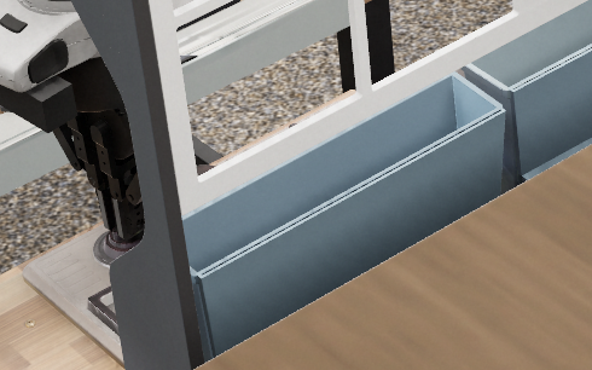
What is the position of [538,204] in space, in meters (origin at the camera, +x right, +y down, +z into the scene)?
(0.138, 0.011, 1.412)

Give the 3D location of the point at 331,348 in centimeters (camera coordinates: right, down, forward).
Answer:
(1.9, 8.8, 133.0)

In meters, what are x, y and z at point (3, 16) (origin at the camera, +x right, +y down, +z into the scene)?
(-0.189, -0.109, 1.605)

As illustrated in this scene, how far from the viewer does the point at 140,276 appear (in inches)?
59.58

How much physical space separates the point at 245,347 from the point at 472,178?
31.5 cm

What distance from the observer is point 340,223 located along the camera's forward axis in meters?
1.54

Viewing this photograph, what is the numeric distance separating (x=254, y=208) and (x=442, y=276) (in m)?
0.22

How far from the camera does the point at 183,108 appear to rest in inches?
55.58

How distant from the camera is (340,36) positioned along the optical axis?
214.0cm

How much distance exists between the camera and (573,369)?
1299 mm

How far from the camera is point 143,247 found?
4.889ft

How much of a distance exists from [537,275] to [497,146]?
0.823 feet

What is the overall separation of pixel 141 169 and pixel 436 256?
0.18 metres

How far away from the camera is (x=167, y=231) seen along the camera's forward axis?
145.1cm

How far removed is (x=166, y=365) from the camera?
1.54m

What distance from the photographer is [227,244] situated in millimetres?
1555
